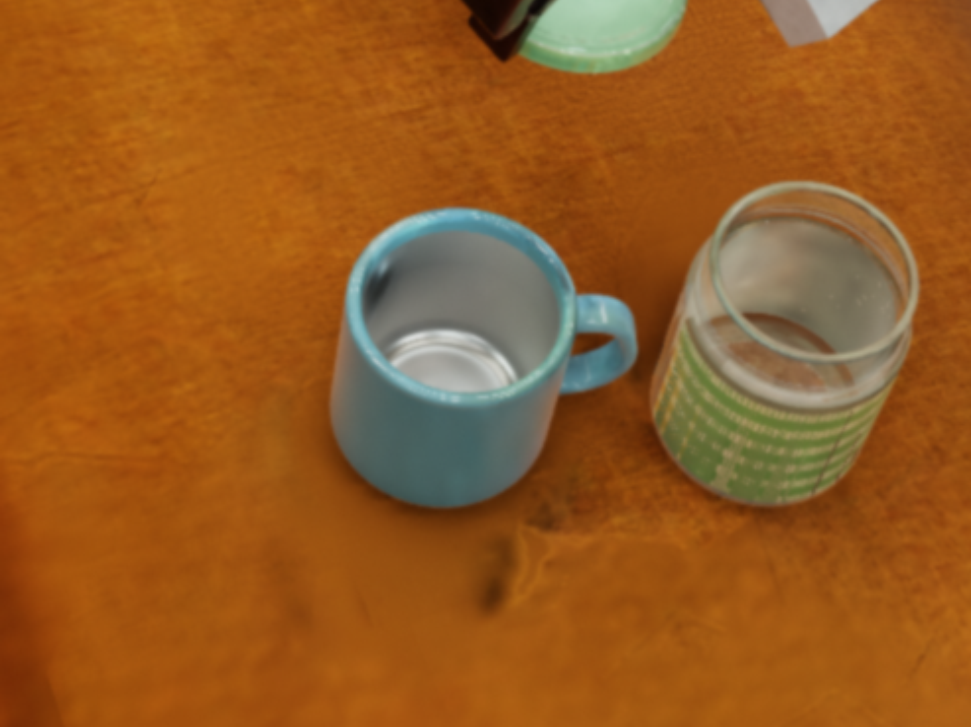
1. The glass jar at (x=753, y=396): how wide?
approx. 85 mm
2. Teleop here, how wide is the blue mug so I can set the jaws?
approx. 110 mm
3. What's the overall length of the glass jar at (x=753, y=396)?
approx. 127 mm
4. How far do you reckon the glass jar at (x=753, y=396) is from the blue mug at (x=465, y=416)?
approx. 104 mm
